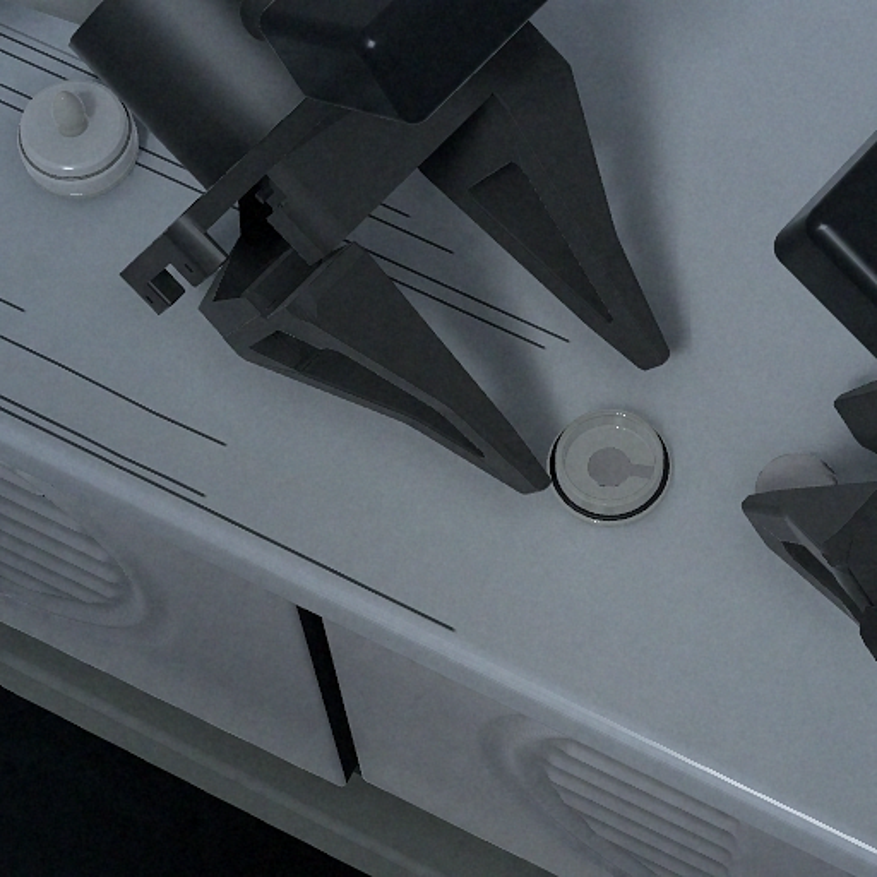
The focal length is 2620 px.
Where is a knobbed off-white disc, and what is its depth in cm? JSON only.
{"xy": [88, 153], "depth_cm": 64.6}
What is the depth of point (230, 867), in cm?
105.3
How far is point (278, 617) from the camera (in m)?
0.767
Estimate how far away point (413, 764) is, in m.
0.856
